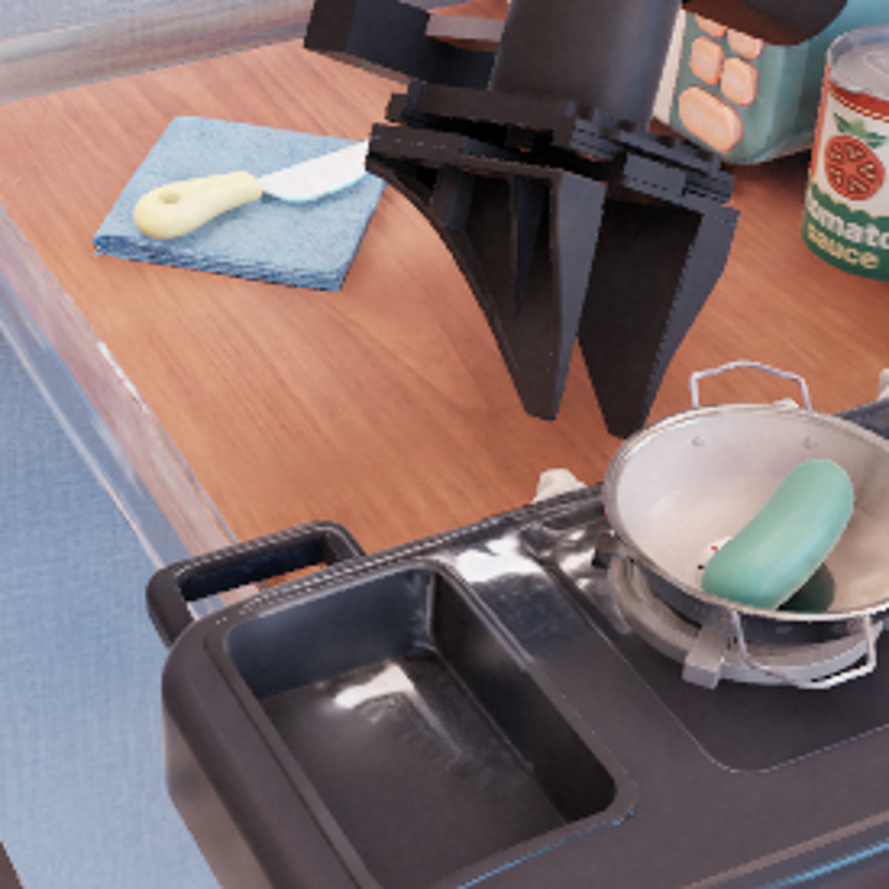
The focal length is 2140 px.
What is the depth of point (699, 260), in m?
0.718
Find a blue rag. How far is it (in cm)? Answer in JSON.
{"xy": [269, 247], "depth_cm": 86.2}
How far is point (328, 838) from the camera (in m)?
0.553
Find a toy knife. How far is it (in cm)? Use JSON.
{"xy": [195, 205], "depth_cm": 86.7}
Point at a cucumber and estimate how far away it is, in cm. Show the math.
Pixel: (761, 544)
Opposite edges: (755, 514), (814, 568)
Size in the image = sqrt((814 - 755)^2 + (568 - 514)^2) = 80 px
Actual size ≈ 2.2 cm
Distance from the camera = focal length * actual size / size in the image = 2140 * 2.2 / 80 = 58.9 cm
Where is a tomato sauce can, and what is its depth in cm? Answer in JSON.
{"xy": [848, 218], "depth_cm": 84.3}
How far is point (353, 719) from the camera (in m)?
0.634
